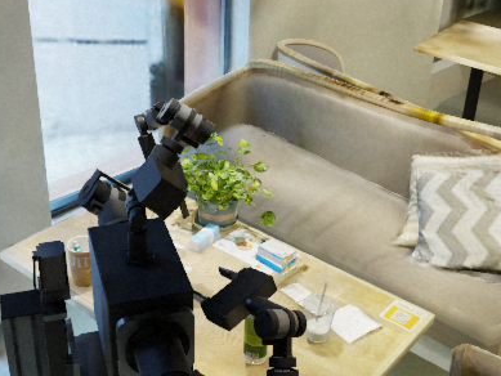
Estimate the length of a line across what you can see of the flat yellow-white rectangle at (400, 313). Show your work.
Actual size ≈ 10.1 cm
Edge pixels: (387, 307), (419, 323)
Size in pixels = sqrt((419 - 387)^2 + (323 - 307)^2) = 36 px
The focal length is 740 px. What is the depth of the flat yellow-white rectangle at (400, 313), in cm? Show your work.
Depth = focal length * actual size / size in pixels = 740 * 10.1 / 36 = 207.6 cm
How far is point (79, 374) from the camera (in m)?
1.582
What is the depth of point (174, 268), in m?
1.552
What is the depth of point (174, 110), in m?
1.956
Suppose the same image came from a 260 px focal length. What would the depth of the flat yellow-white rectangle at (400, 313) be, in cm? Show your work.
Depth = focal length * actual size / size in pixels = 260 * 10.1 / 36 = 72.9 cm
